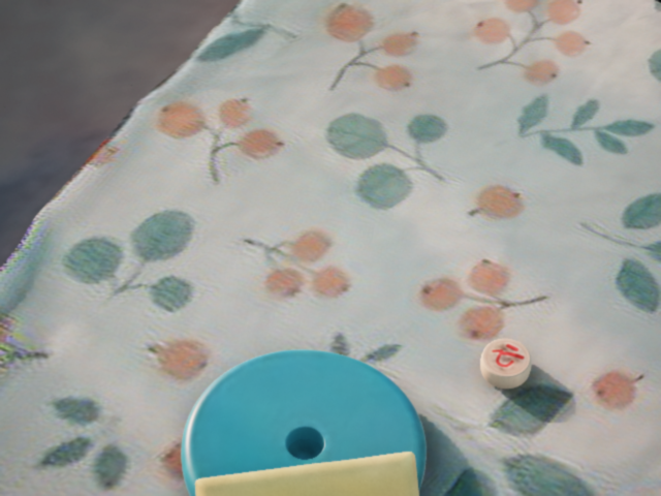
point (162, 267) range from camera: 102 cm
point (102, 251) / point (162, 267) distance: 3 cm
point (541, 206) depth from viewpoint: 105 cm
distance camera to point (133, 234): 103 cm
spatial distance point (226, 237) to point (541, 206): 17 cm
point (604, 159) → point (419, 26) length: 14 cm
